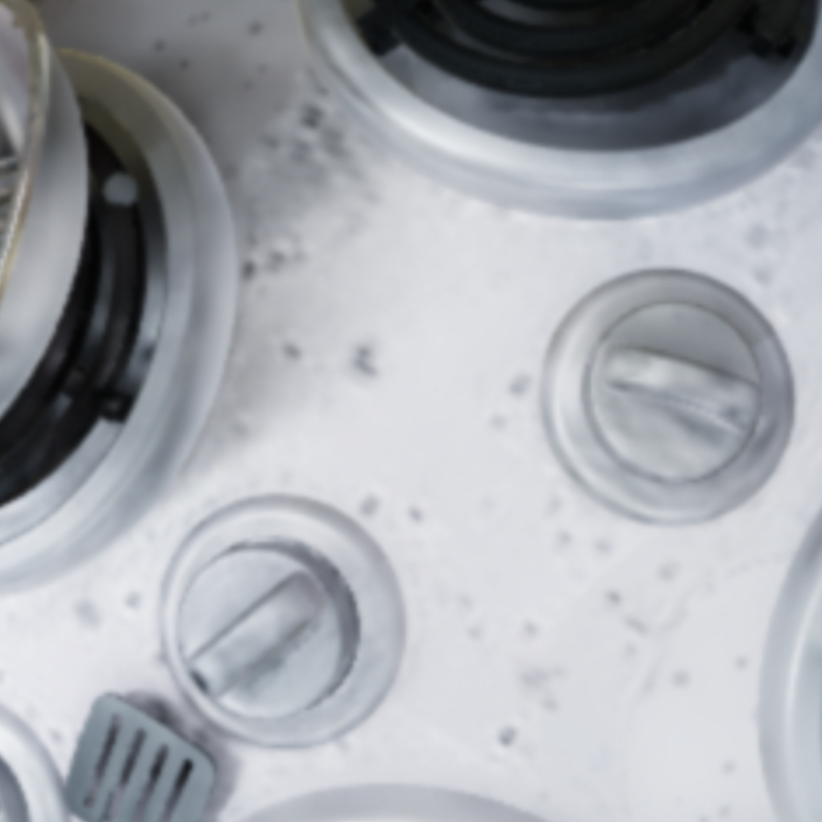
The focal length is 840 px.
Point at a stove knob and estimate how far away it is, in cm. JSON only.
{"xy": [274, 645], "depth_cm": 15.2}
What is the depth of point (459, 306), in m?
0.171
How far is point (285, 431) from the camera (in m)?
0.171
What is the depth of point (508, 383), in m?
0.171
